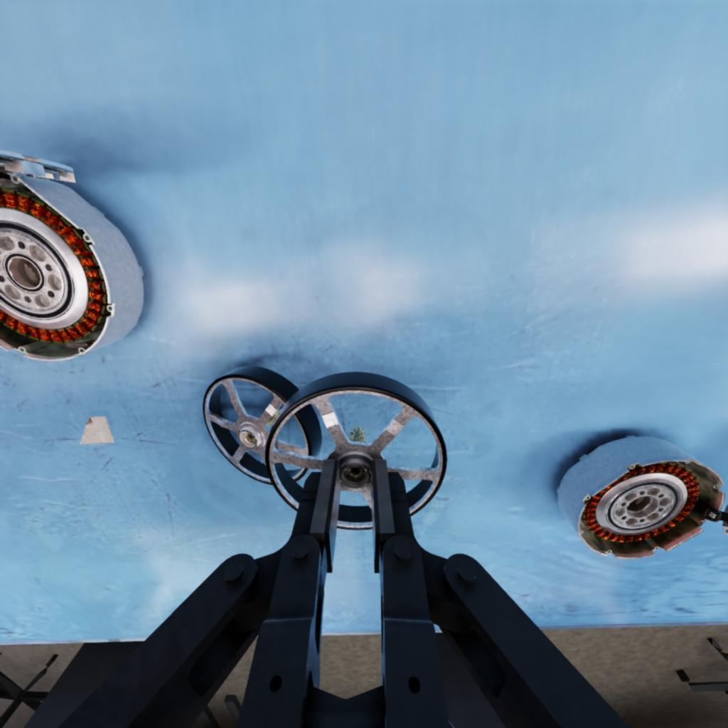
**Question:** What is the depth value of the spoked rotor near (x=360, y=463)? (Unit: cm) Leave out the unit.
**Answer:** 12.9

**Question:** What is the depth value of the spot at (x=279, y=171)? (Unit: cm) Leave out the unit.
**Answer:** 15.8

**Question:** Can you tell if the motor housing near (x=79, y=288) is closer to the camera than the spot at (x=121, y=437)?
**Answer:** Yes.

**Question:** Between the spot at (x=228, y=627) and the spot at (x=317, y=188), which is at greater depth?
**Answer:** spot at (x=317, y=188)

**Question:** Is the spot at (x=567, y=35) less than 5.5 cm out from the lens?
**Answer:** No.

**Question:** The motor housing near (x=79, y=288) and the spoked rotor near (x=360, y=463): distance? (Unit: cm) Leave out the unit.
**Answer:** 17.6

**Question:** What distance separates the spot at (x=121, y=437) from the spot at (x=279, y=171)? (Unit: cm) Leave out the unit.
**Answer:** 23.2

